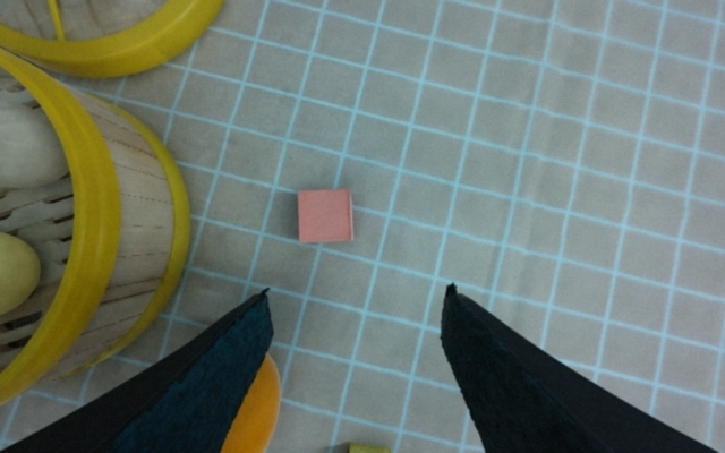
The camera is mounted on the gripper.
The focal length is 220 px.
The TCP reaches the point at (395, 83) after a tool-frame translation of 3.0 cm right, 11.1 cm up and 14.1 cm forward.
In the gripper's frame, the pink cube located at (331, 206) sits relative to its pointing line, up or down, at 2.4 cm up.
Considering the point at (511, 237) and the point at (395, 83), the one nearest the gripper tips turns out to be the point at (511, 237).
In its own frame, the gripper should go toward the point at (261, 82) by 8.2 cm left and 11.2 cm up.
